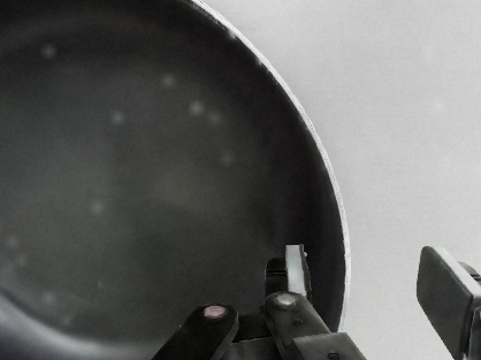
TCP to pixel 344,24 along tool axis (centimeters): 11
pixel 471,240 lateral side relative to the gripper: right
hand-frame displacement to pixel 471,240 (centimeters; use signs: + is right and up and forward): (9, -4, 11)
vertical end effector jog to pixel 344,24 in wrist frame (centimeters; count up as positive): 9
